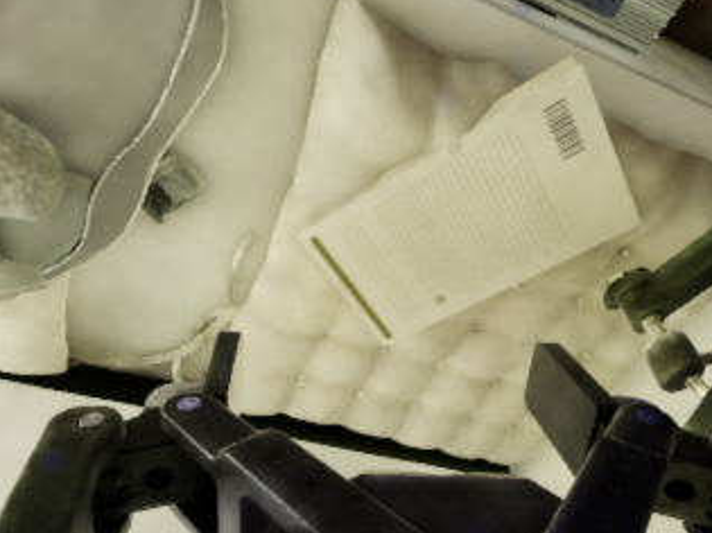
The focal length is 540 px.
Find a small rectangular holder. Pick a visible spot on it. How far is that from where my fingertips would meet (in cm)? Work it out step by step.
Where the fingertips would meet: at (385, 348), depth ≈ 17.5 cm
Small rectangular holder: at (170, 186), depth ≈ 46.6 cm
Ahead = object depth - fingertip depth = 46.6 - 17.5 = 29.1 cm
Right of the fingertips ≈ -15.0 cm
Down from the fingertips ≈ -12.2 cm
Total distance = sqrt(ahead^2 + right^2 + down^2) = sqrt(29.1^2 + (-15.0)^2 + (-12.2)^2) = 34.9 cm
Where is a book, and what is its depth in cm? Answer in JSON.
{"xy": [430, 263], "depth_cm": 43.8}
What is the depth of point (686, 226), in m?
0.44
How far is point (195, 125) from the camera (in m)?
0.45
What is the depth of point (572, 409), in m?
0.14
